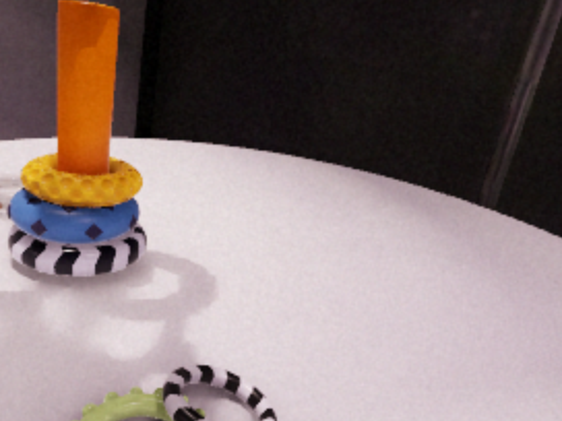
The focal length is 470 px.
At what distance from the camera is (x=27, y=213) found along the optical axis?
31.6 centimetres

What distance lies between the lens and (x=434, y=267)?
19.59 inches

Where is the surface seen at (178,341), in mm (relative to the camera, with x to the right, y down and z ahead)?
(-67, 83, 292)

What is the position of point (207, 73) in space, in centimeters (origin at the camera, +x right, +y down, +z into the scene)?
(-30.9, -54.9, 185.6)

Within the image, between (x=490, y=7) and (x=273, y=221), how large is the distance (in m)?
0.964

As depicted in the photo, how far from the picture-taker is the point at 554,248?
0.643 metres

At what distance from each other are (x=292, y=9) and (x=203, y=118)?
0.577m

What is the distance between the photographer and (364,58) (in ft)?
4.619

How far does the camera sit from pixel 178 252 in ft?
1.357

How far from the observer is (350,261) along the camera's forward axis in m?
0.470

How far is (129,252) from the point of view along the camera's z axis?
350 mm

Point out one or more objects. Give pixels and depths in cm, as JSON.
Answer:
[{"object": "blue hoop", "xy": [79, 230], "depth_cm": 31.9}, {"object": "orange stand", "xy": [85, 153], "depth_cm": 33.1}, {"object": "yellow-orange hoop", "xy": [42, 168], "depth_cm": 32.4}]

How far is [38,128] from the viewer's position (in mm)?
1759
